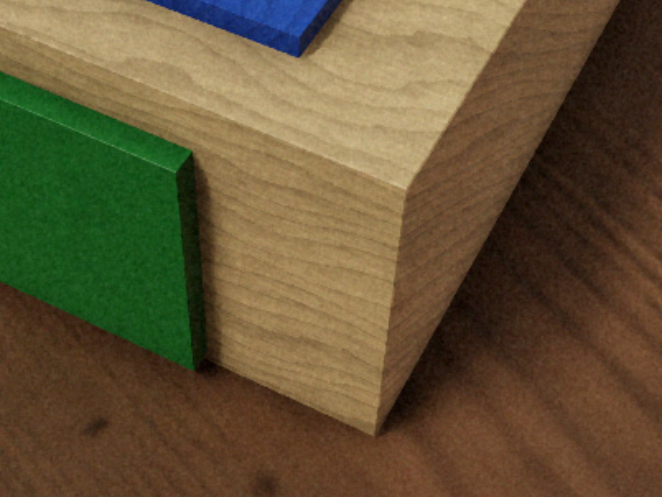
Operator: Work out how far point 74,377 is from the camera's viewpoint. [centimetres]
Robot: 27.5 centimetres.
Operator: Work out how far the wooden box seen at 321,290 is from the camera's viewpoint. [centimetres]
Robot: 23.7 centimetres.
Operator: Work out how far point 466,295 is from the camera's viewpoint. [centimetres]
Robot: 29.2 centimetres.
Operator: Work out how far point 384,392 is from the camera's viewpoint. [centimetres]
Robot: 25.7 centimetres.
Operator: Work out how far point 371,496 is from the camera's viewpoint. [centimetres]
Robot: 26.0 centimetres.
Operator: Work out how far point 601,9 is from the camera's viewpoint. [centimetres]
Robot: 32.8 centimetres.
